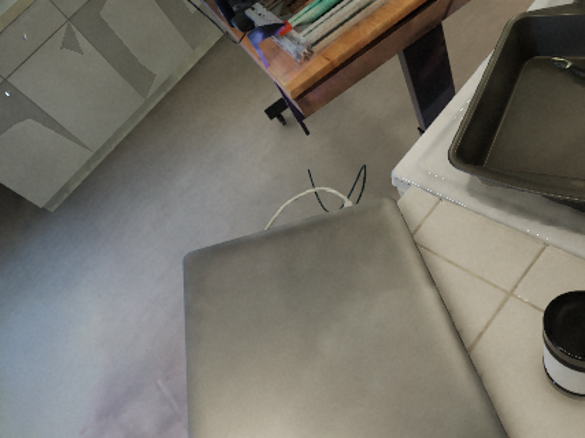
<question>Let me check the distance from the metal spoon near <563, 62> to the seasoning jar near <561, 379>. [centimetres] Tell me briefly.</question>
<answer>~33.6 centimetres</answer>
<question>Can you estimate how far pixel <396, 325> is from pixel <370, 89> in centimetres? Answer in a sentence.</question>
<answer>It comes to 178.7 centimetres.</answer>
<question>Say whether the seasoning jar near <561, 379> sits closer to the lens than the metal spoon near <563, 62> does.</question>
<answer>yes</answer>
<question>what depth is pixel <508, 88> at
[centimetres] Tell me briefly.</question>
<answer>Maybe 46.5 centimetres.</answer>
